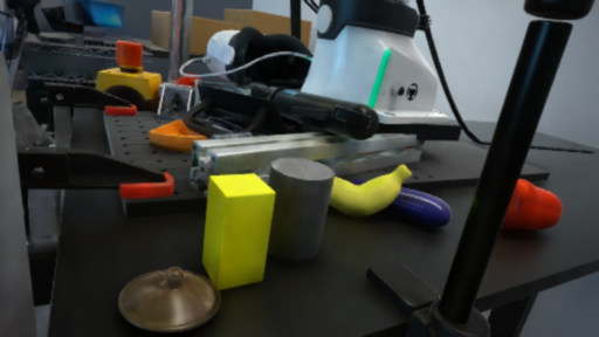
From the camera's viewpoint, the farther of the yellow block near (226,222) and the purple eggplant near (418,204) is the purple eggplant.
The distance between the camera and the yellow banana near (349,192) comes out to 0.33m.
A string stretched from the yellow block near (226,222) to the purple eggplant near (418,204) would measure 0.20m.
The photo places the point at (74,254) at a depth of 0.22m.
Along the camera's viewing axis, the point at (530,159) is 0.71m out.
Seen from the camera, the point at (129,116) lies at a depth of 0.50m.
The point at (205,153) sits 0.30m from the camera.
